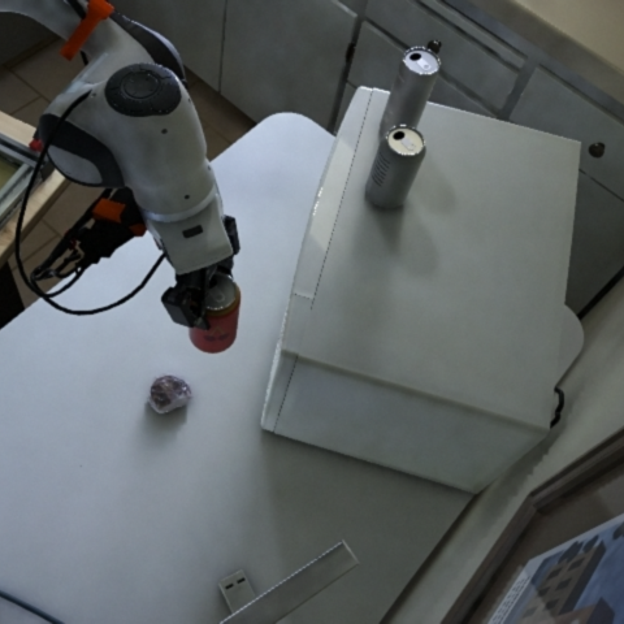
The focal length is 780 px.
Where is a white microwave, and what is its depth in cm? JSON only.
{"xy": [458, 281], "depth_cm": 113.3}
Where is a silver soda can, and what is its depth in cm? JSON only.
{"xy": [410, 146], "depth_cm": 109.7}
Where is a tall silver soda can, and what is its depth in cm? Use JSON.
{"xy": [401, 98], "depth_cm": 117.2}
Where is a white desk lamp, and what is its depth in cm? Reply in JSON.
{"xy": [337, 560], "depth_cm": 95.7}
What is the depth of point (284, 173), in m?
1.597
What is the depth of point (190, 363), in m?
1.380
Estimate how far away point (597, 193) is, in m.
1.740
